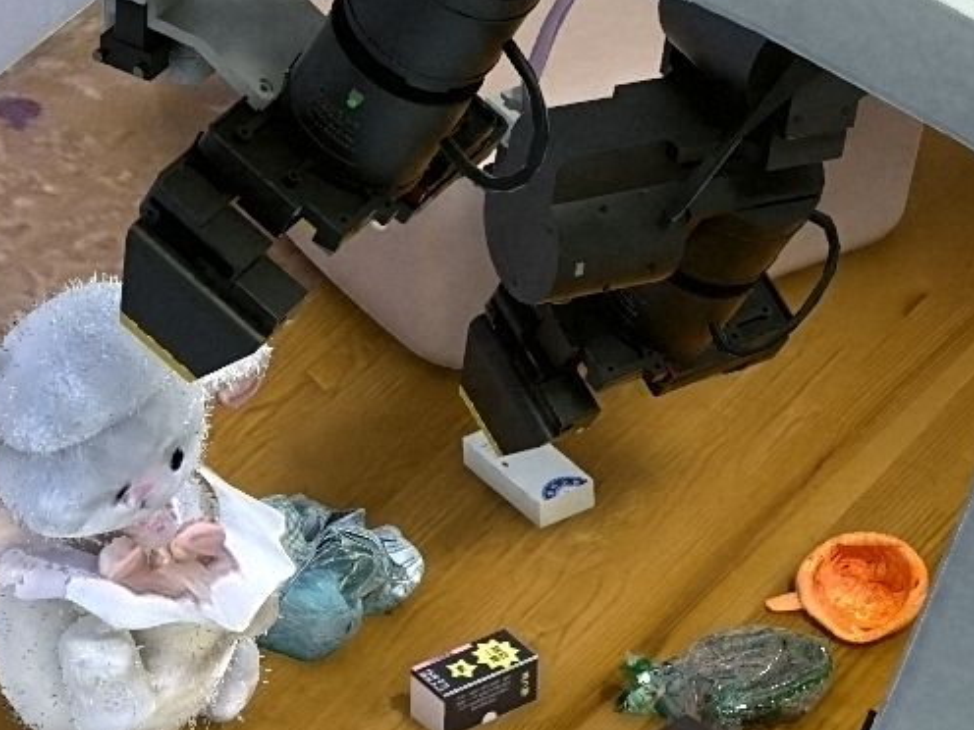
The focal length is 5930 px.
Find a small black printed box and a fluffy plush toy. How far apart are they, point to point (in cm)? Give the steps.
Small black printed box: at (486, 693), depth: about 239.7 cm
Fluffy plush toy: at (71, 430), depth: about 223.5 cm
Gap across the image: about 18.7 cm
Depth gap = 239.7 - 223.5 = 16.2 cm
Distance = sqrt(gap across the image^2 + depth gap^2) = sqrt(18.7^2 + 16.2^2) = 24.7 cm
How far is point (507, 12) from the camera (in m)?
1.96
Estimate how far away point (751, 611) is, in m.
2.47
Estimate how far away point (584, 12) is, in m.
2.76
